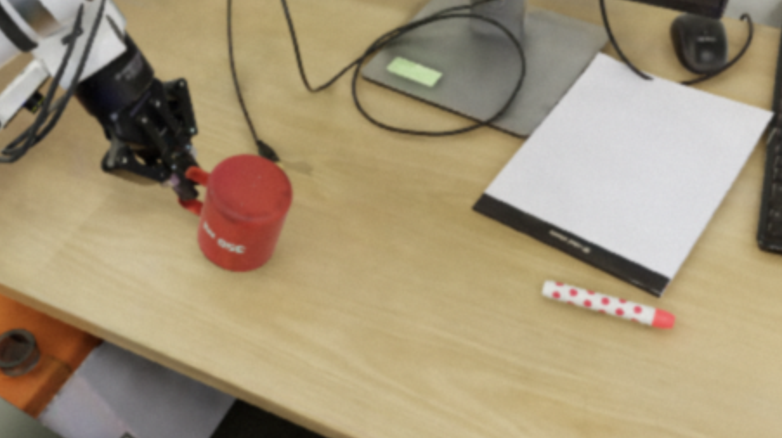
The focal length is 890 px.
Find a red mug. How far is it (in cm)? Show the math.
Location: (257, 187)
Edge pixels: (213, 263), (249, 154)
Apparent span = √((249 - 213)² + (263 - 154)²) = 115 px
True span ≈ 12.0 cm
Distance from the camera = focal length × true span / apparent span = 890 × 12.0 / 115 = 92.9 cm
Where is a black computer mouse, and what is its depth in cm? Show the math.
Location: (703, 51)
Edge pixels: (671, 44), (728, 44)
Apparent span = 728 - 671 = 57 px
True span ≈ 6.5 cm
Distance from the camera = focal length × true span / apparent span = 890 × 6.5 / 57 = 101.5 cm
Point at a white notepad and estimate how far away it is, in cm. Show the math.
Location: (638, 191)
Edge pixels: (546, 117), (714, 213)
Apparent span = √((714 - 546)² + (213 - 117)²) = 193 px
True span ≈ 21.5 cm
Distance from the camera = focal length × true span / apparent span = 890 × 21.5 / 193 = 99.1 cm
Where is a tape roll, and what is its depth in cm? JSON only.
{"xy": [13, 345], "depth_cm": 117.3}
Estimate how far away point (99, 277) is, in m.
0.961
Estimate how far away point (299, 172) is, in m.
1.037
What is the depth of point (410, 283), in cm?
91.9
